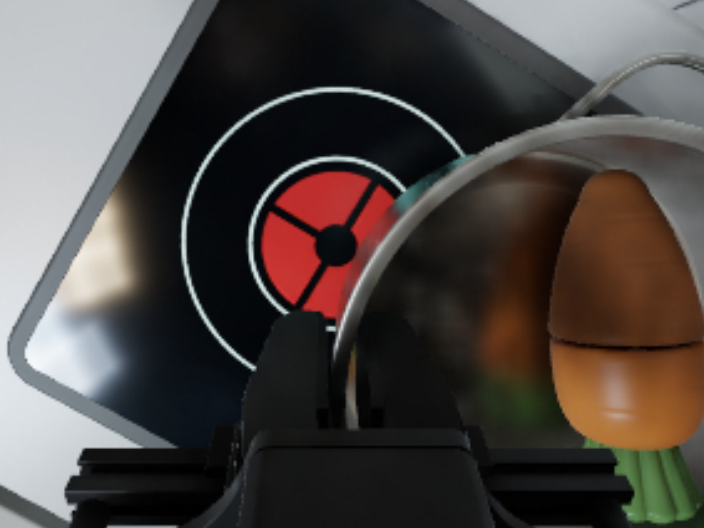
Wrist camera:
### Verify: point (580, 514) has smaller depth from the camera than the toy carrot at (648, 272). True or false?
True.

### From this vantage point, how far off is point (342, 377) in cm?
Approximately 12.7 cm.

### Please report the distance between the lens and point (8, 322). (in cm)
Approximately 20.6 cm.

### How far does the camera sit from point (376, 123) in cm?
Approximately 19.7 cm.

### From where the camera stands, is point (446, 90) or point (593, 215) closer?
Point (593, 215).

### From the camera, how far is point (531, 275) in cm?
Approximately 18.1 cm.

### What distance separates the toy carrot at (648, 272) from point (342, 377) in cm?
Approximately 8.0 cm.

